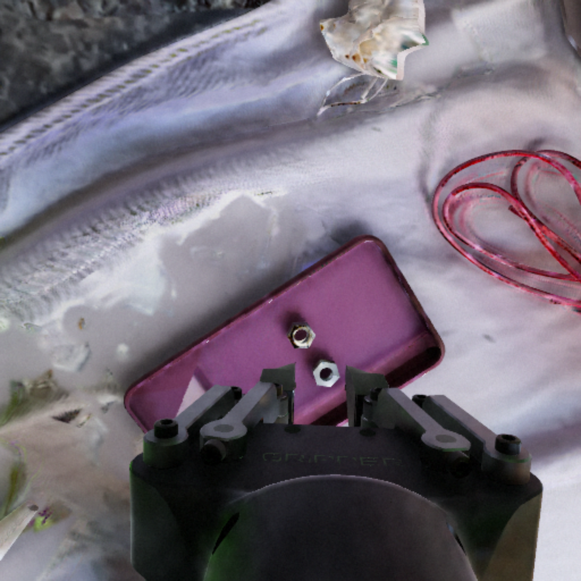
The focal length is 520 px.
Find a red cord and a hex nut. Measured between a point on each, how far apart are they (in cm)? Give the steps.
Red cord: at (514, 208), depth ≈ 26.5 cm
Hex nut: at (327, 363), depth ≈ 27.4 cm
Difference across the image ≈ 12.5 cm
Depth difference = 27.4 - 26.5 = 0.9 cm
Straight-line distance = sqrt(difference across the image^2 + depth difference^2) = sqrt(12.5^2 + 0.9^2) = 12.5 cm
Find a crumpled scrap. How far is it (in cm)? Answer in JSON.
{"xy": [364, 41], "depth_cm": 23.8}
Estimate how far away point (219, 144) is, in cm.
25.4
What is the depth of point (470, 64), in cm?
26.7
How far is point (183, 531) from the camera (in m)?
0.103
